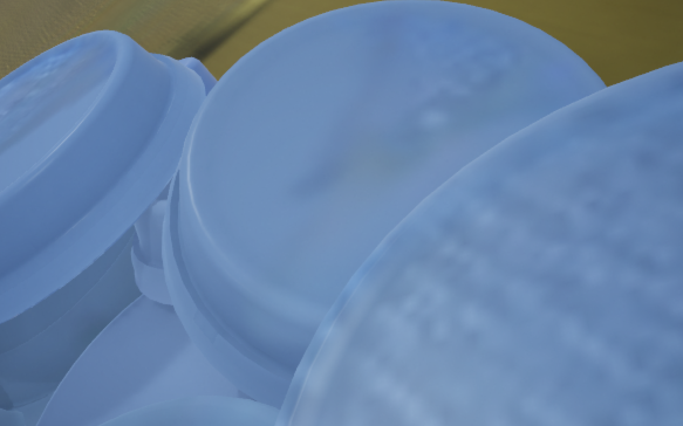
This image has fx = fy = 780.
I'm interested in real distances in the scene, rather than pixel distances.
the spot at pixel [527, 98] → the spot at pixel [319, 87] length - 0.03 metres
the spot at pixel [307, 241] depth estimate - 0.11 metres
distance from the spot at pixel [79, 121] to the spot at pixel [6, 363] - 0.07 metres
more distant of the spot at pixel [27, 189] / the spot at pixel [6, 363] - the spot at pixel [6, 363]
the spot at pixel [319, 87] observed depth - 0.13 metres
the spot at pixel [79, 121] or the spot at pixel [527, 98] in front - the spot at pixel [527, 98]
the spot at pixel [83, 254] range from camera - 0.14 metres
